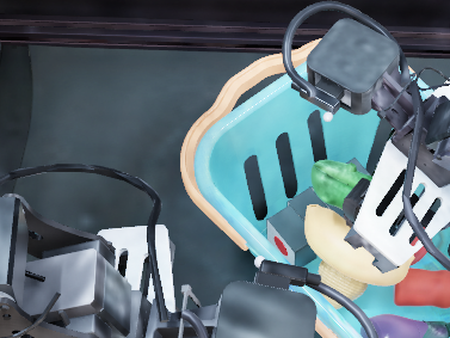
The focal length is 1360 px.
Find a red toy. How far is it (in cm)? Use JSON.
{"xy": [441, 292], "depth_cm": 103.2}
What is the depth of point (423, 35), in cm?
116.9
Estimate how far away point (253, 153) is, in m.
1.01
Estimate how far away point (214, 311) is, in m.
0.66
